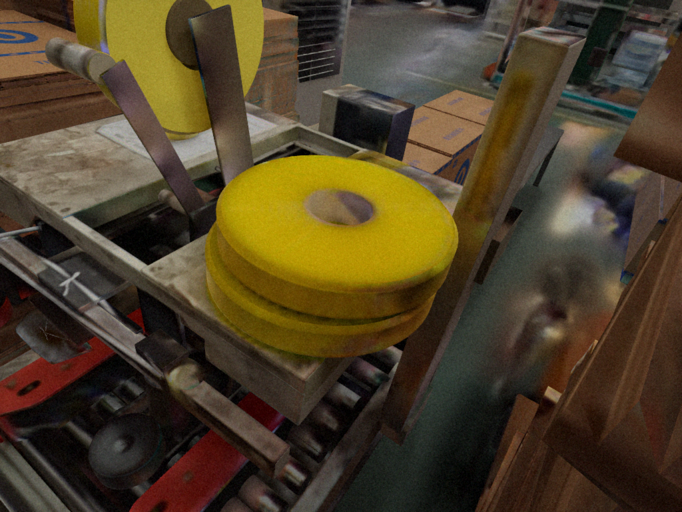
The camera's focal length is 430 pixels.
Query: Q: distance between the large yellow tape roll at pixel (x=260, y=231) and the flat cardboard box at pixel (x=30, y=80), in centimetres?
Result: 88.0 centimeters
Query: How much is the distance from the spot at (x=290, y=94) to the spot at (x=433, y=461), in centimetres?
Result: 141.6 centimeters
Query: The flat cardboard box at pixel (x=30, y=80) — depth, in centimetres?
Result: 96.7 centimeters
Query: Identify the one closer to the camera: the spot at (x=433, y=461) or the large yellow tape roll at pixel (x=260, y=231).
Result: the large yellow tape roll at pixel (x=260, y=231)
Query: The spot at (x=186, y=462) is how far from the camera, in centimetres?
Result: 71.1 centimeters
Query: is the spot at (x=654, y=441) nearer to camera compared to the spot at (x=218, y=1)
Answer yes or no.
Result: yes
